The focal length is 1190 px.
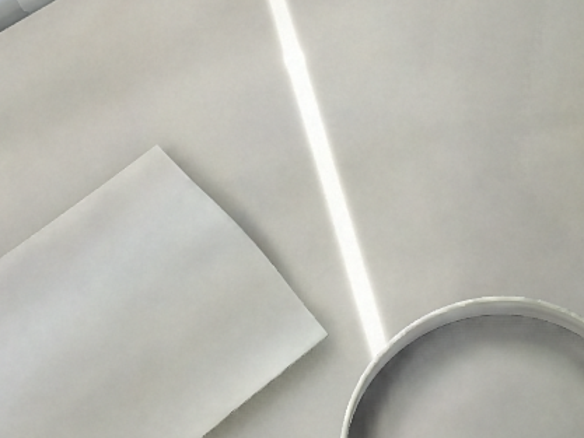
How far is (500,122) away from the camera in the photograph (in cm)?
36.8

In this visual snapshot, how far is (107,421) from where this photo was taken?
0.339 metres

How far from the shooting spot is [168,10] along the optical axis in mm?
399

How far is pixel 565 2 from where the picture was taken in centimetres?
38.4

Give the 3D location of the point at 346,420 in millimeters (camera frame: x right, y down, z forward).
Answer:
(10, 36, 214)

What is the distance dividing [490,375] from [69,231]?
17.8 cm

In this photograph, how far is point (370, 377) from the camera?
0.721 ft

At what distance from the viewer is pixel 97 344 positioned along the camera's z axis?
346mm

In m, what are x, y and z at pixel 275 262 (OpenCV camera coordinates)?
(-0.005, 0.013, 0.357)

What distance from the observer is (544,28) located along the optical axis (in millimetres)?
380

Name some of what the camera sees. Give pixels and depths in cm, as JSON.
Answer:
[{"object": "white paper", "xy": [63, 323], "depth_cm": 35.0}]

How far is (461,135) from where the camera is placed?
0.368 m

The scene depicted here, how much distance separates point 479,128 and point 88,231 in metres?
0.122
